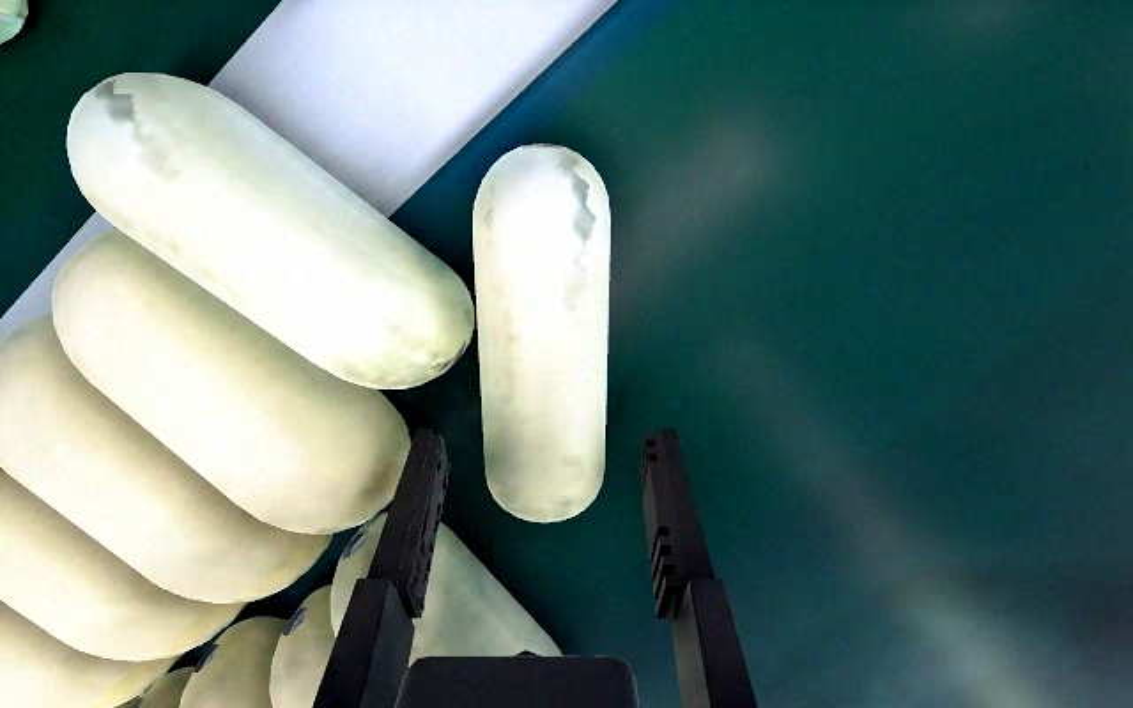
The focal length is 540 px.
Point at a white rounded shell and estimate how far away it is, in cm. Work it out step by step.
Position in the image: (551, 399)
Edge pixels: (541, 143), (541, 522)
Span in the image = 522 - 143 = 379 px
Physical span ~ 8.6 cm
Depth = focal length * physical span / span in the image = 540 * 8.6 / 379 = 12.3 cm
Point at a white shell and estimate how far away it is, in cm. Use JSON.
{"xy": [165, 128], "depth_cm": 10.1}
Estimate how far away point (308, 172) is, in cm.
12.4
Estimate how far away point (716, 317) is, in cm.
15.2
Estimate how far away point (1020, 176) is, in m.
0.14
